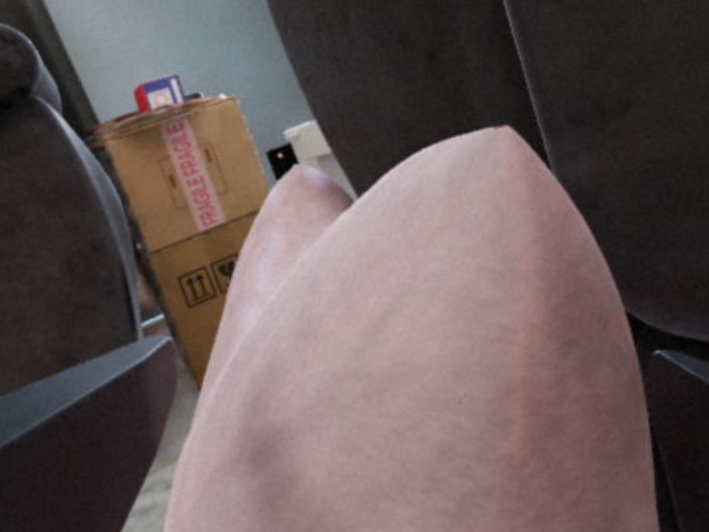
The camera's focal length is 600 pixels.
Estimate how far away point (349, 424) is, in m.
0.078
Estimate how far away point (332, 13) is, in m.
0.308
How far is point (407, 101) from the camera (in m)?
0.282
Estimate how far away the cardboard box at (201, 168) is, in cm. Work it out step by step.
Real size ≈ 23.7 cm
Endpoints: (121, 198), (255, 149)
Size in the image = √((255 − 121)² + (198 − 149)²) = 143 px
Distance = focal length × real size / size in the image = 600 × 23.7 / 143 = 99.4 cm
